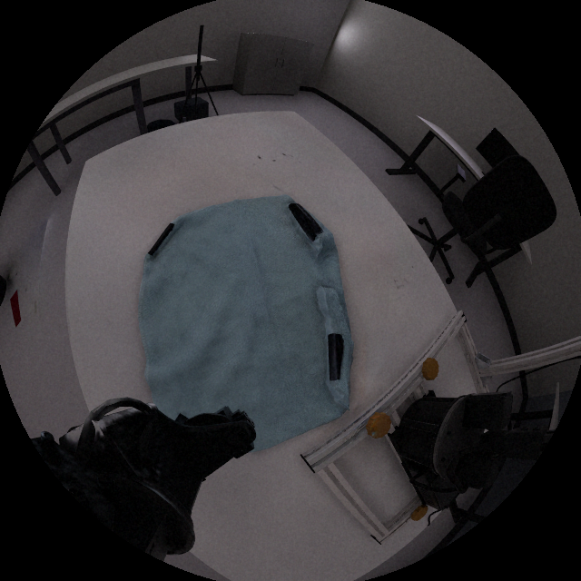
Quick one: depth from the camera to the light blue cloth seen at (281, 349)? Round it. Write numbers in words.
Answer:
twenty centimetres
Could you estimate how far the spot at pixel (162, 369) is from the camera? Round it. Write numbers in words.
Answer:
sixteen centimetres
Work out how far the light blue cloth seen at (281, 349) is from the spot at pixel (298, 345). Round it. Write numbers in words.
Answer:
two centimetres
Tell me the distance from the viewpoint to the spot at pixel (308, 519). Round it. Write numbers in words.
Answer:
fourteen centimetres
